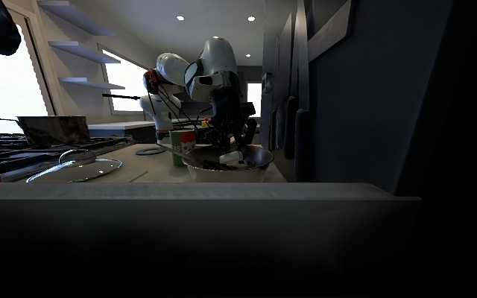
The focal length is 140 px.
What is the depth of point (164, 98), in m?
0.875
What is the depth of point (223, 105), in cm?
33.2
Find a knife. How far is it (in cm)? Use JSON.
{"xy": [301, 154], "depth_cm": 23.3}
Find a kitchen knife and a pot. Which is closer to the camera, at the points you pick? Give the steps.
Kitchen knife: pixel (288, 144), depth ≈ 30.0 cm
Pot: pixel (35, 127), depth ≈ 47.9 cm
Comparison: 30.0 < 47.9
Closer: kitchen knife
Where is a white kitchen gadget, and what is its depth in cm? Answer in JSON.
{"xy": [228, 157], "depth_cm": 27.0}
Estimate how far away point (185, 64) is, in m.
0.553
